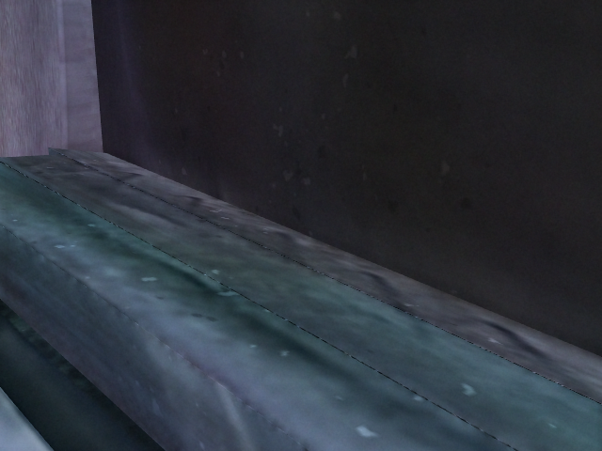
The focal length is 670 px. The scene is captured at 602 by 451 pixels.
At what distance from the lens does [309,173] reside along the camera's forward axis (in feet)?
1.488

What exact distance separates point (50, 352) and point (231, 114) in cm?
21.1

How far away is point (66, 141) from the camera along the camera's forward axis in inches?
25.33

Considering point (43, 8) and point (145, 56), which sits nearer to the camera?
point (145, 56)

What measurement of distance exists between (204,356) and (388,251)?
168 millimetres

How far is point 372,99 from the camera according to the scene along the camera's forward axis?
0.399 meters

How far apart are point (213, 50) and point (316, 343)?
28.3cm

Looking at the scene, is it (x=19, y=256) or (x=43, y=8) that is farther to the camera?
(x=43, y=8)

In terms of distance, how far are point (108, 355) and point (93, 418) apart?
4.3 cm

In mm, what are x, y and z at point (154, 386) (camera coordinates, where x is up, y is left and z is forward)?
(-75, 68, 311)

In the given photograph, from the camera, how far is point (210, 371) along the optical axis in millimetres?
274

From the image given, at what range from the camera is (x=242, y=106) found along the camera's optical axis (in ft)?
1.610

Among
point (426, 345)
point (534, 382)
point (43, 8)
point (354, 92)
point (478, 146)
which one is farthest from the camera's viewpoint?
point (43, 8)

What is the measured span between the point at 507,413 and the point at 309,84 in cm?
25.3

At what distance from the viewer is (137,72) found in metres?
0.586

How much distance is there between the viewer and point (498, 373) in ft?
0.940

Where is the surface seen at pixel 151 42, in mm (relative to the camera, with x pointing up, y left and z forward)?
(153, 125, 559)

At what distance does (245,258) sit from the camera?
1.284 ft

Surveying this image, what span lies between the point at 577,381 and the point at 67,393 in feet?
0.885

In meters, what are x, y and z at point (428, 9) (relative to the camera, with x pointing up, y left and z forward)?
(0.115, -0.068, 0.357)

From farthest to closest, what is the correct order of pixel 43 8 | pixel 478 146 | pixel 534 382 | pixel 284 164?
pixel 43 8 > pixel 284 164 > pixel 478 146 > pixel 534 382

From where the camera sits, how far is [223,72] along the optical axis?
498 mm

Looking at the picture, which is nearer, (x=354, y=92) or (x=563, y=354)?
(x=563, y=354)
